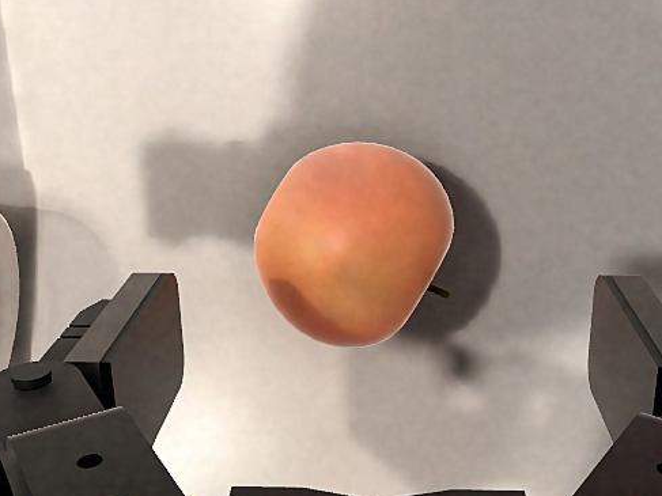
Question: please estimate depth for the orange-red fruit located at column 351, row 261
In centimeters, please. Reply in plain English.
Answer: In this image, the depth of the orange-red fruit located at column 351, row 261 is roughly 18.0 cm.

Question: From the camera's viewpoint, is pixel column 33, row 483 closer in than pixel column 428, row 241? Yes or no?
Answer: yes

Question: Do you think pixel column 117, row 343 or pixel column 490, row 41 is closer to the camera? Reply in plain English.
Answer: Between pixel column 117, row 343 and pixel column 490, row 41, the lens is nearest to pixel column 117, row 343.

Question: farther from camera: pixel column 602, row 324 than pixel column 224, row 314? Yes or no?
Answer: no

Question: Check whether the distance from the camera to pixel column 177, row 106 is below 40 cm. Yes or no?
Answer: yes

